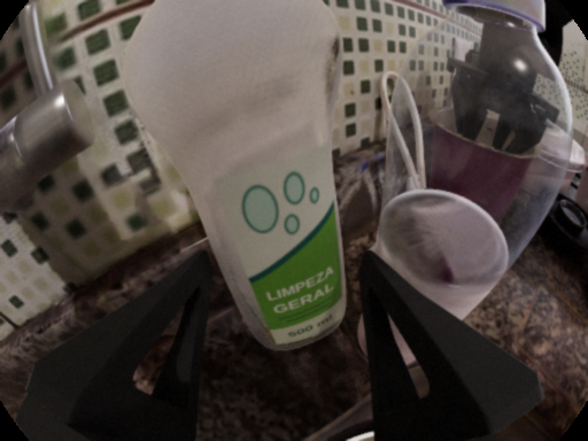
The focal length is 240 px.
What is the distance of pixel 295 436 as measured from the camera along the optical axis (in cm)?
10.9

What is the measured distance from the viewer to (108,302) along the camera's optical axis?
0.384 feet

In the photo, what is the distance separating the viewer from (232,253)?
8.7 cm

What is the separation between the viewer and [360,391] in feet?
0.421

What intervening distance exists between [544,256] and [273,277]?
308 millimetres

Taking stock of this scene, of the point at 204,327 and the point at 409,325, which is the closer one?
the point at 409,325

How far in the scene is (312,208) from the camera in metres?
0.085

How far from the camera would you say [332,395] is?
129 mm

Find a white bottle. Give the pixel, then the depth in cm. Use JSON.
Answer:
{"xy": [202, 61], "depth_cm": 4.4}

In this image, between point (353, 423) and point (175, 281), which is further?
point (353, 423)

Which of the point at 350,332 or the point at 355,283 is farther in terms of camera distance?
the point at 355,283

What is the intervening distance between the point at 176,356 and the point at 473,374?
9.0 centimetres

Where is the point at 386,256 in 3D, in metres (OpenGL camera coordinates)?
(0.032, -0.013, -0.078)

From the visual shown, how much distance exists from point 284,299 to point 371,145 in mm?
166

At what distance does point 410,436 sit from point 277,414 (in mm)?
119

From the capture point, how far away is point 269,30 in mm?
44

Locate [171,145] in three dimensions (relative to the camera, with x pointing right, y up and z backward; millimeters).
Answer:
(-34, 21, -58)

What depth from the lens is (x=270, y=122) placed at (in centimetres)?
5.9

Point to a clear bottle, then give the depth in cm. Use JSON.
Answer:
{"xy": [488, 138], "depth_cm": 3.1}
